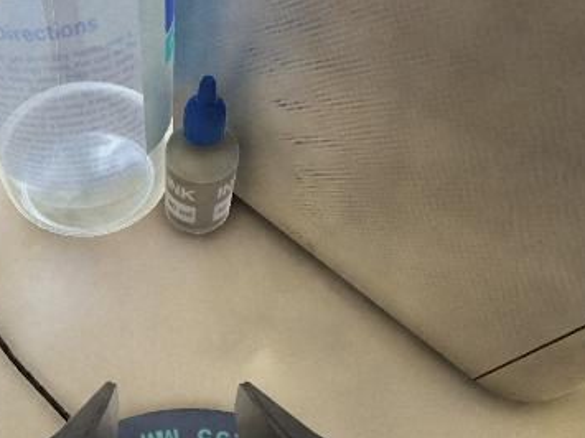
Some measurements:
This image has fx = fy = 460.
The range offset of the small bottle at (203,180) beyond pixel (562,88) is 6.8cm.
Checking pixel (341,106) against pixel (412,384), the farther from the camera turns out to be pixel (412,384).
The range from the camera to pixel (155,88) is 19.1cm.
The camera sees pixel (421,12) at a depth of 15.8cm.
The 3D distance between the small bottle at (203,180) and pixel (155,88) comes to 4.7cm.
